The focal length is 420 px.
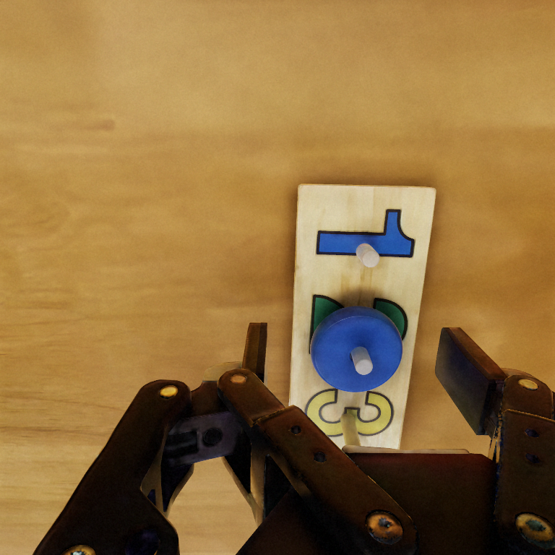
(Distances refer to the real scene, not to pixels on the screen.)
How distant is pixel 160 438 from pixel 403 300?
0.383 ft

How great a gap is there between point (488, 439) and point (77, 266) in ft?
0.714

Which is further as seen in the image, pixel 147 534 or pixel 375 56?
pixel 375 56

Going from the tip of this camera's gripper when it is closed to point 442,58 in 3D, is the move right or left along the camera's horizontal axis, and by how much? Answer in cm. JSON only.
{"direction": "right", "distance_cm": 3.3}

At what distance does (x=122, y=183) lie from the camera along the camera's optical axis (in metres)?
0.171

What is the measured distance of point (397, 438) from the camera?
19.9cm

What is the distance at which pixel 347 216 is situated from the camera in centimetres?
16.4

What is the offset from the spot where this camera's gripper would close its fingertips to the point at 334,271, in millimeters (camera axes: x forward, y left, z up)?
(1, 6, 28)

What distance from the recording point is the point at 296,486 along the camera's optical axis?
8.2cm

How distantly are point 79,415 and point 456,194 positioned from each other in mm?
205

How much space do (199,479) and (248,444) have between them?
12.3cm

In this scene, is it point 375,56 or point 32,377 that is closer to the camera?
point 375,56

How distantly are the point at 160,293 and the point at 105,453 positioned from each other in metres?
0.104

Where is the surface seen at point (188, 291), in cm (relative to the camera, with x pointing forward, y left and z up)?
(18.7, 4.0, -0.6)

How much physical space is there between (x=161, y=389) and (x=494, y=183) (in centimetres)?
15.1

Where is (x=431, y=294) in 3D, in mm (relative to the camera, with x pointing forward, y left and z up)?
(188, -70, -8)

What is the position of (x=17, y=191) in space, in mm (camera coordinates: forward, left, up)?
(172, 107, 36)

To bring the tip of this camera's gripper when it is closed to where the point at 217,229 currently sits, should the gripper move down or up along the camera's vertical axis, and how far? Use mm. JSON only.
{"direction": "up", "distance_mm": 46}

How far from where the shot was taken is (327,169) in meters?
0.170

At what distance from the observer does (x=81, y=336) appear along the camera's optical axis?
0.194 metres

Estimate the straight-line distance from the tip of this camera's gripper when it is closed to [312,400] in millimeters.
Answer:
40

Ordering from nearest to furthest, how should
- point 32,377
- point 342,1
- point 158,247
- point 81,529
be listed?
1. point 81,529
2. point 342,1
3. point 158,247
4. point 32,377

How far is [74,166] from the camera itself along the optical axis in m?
0.169

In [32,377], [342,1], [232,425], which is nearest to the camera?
[232,425]

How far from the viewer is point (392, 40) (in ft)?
0.507

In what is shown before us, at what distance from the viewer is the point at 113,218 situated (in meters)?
0.176

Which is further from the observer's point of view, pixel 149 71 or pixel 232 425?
pixel 149 71
